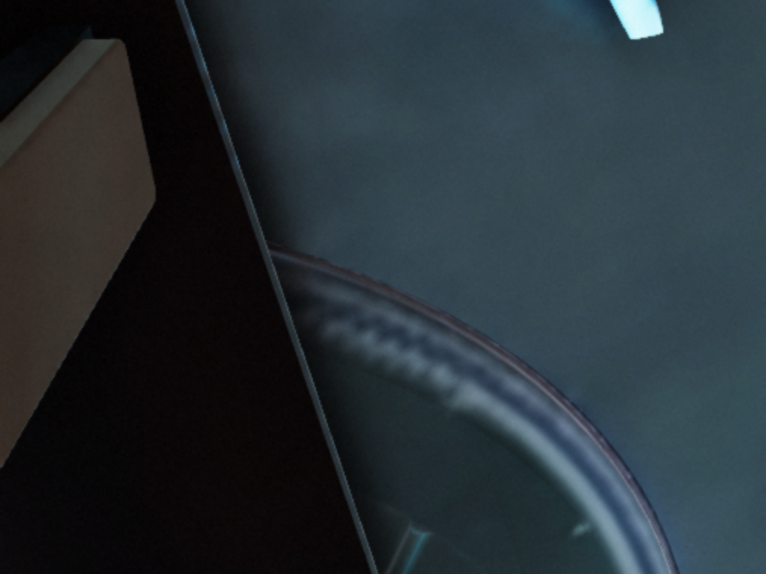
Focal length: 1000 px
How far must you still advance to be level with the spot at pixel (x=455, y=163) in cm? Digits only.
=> 5.4
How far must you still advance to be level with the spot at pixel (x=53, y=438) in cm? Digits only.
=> 1.3
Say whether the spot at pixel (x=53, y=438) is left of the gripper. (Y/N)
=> Y
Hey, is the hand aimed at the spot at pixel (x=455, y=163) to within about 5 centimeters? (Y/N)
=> Y
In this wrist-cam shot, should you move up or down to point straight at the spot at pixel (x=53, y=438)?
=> down
